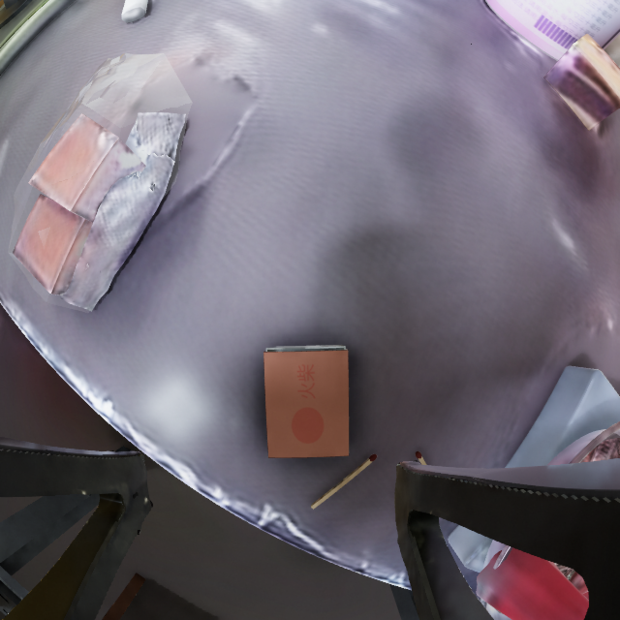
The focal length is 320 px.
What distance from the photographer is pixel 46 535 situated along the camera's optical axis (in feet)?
0.789

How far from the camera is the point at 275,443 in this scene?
0.422 ft

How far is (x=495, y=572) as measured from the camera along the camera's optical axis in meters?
0.089

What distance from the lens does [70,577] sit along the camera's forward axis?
0.034 m

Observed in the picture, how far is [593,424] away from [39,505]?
578 mm

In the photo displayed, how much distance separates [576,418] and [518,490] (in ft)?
0.492

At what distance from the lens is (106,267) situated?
137mm

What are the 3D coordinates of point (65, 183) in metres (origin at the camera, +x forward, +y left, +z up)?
(0.104, 0.107, 0.055)

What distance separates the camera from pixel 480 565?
0.111 m

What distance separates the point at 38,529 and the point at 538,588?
48.9 centimetres

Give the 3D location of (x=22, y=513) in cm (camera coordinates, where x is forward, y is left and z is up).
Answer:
(23.1, 37.0, -26.3)

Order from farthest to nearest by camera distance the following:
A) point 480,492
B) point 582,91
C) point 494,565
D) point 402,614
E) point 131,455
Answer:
1. point 402,614
2. point 582,91
3. point 494,565
4. point 131,455
5. point 480,492

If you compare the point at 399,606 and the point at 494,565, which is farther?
the point at 399,606

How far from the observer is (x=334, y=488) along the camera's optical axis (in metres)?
0.139

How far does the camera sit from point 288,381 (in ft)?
0.427

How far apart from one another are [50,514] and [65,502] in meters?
0.040

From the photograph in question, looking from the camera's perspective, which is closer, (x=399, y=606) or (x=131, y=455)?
(x=131, y=455)
